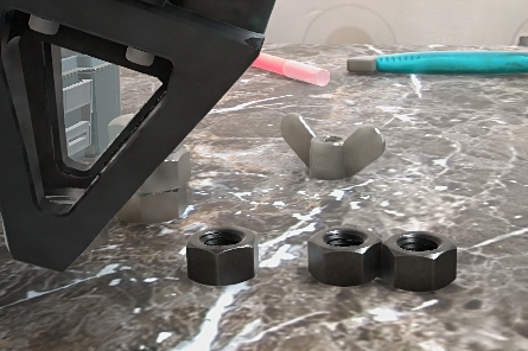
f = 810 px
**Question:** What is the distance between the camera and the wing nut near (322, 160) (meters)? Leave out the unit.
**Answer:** 0.349

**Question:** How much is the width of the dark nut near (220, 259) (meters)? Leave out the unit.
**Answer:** 0.022

